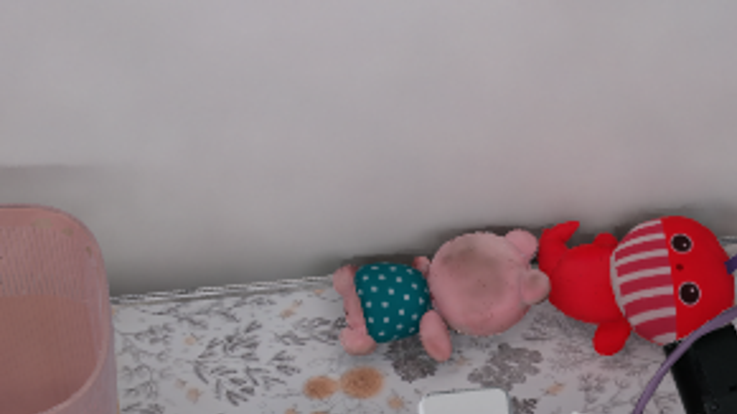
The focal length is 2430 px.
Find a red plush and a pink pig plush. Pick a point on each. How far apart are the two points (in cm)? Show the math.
Red plush: at (662, 306), depth ≈ 231.8 cm
Pink pig plush: at (499, 280), depth ≈ 233.2 cm
Offset in the image plane ≈ 15.8 cm
Depth offset = 233.2 - 231.8 = 1.4 cm
Straight-line distance = √(offset in the image plane² + depth offset²) = √(15.8² + 1.4²) = 15.9 cm
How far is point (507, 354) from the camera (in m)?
2.37
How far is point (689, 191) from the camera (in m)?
2.44
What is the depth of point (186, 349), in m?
2.37
